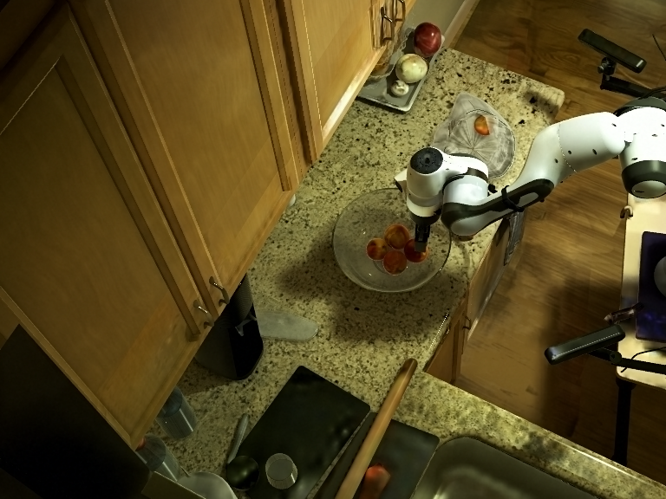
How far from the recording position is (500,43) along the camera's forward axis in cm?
404.2

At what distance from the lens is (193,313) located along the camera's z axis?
6.223 ft

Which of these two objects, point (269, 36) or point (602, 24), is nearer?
point (269, 36)

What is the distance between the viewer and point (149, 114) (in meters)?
1.442

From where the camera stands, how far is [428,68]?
9.333 feet

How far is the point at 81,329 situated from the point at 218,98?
1.404 feet

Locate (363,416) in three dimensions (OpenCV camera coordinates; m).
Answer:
(0.074, 0.399, 2.433)

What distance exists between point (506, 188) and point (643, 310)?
65.2cm

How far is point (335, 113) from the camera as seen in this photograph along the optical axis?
217.9 cm

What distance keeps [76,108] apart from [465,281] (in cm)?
147.7

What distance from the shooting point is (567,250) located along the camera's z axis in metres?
3.609

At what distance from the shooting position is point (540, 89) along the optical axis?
2832mm

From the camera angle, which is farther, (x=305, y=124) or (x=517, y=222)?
(x=517, y=222)

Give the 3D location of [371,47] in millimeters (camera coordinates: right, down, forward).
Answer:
(85, -444, 2233)

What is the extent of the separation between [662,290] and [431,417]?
0.675 metres

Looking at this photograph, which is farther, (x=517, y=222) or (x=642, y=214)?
(x=517, y=222)

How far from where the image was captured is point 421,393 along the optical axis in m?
2.457
